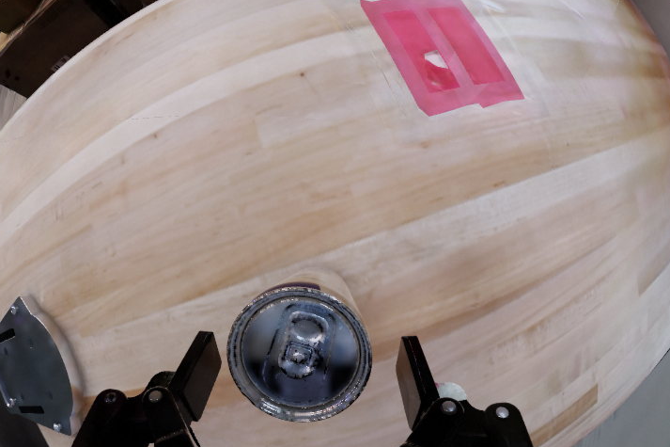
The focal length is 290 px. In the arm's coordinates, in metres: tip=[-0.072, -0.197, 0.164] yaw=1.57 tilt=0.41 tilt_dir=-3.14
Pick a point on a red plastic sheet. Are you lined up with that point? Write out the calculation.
Red plastic sheet: at (505, 87)
Going straight down, the gripper lands at: (315, 305)
Gap right in the picture ≈ 0.192 m
Gap up in the picture ≈ 0.209 m
Picture right, in the arm's axes = (cos(yaw), sin(yaw)) = (cos(1.57), sin(1.57)) = (0.001, 1.000)
Picture up, in the arm's axes = (-sin(yaw), cos(yaw)) = (-1.000, 0.001)
Move = gap right × picture right + gap up × picture up = 0.192 × (0.001, 1.000) + 0.209 × (-1.000, 0.001) = (-0.209, 0.192) m
Goal = tip + move = (-0.072, -0.197) + (-0.209, 0.192) = (-0.281, -0.005) m
Length of the move = √((-0.209)² + 0.192²) = 0.284 m
Lined up (within 0.02 m)? 0.284 ≥ 0.02, so no
